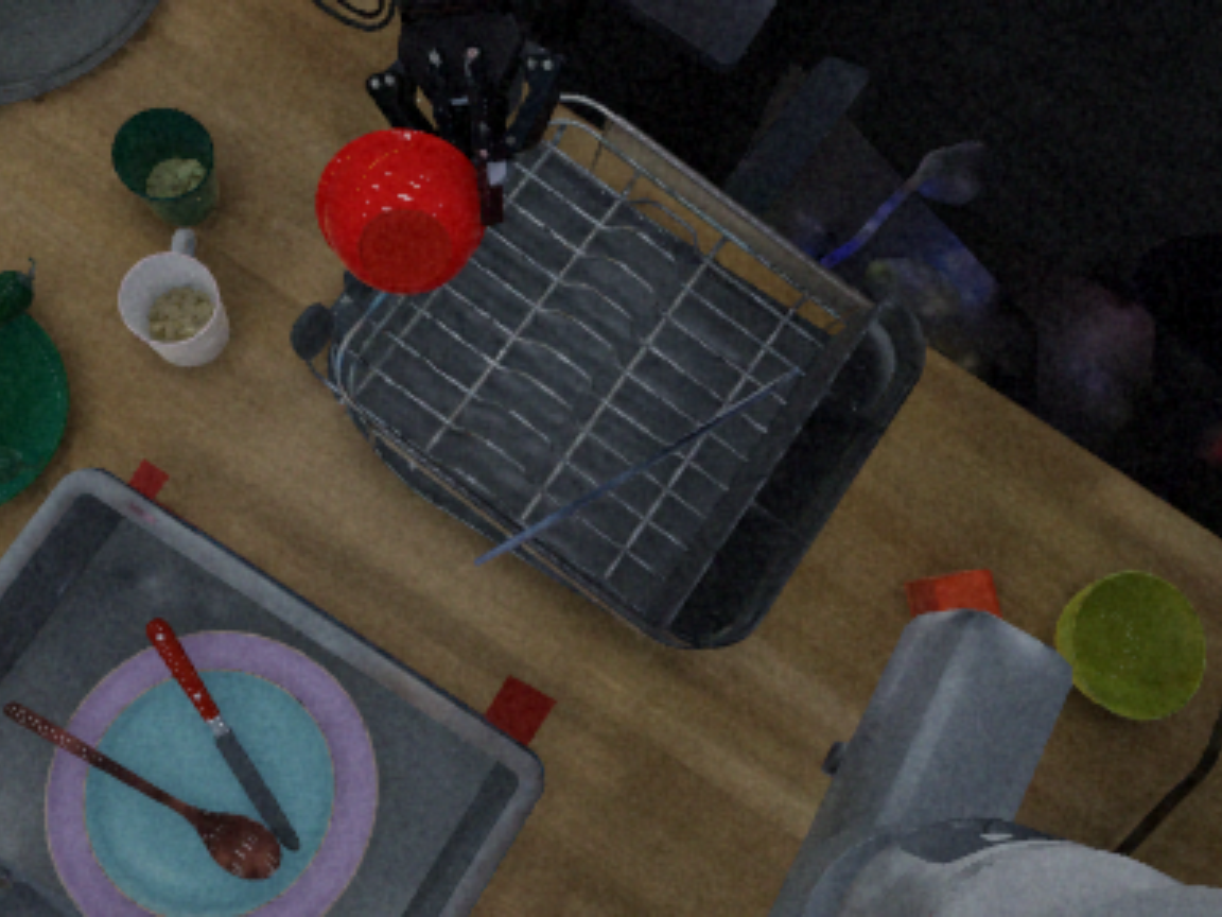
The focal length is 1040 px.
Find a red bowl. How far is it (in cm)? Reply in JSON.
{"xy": [380, 183], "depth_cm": 61.3}
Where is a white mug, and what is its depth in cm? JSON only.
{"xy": [144, 272], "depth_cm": 79.7}
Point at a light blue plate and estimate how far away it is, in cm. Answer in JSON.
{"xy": [151, 870], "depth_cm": 78.9}
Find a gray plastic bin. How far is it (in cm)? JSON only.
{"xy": [65, 625], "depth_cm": 81.3}
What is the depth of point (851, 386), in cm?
86.6
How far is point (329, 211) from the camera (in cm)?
63.5
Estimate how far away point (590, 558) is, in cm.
84.2
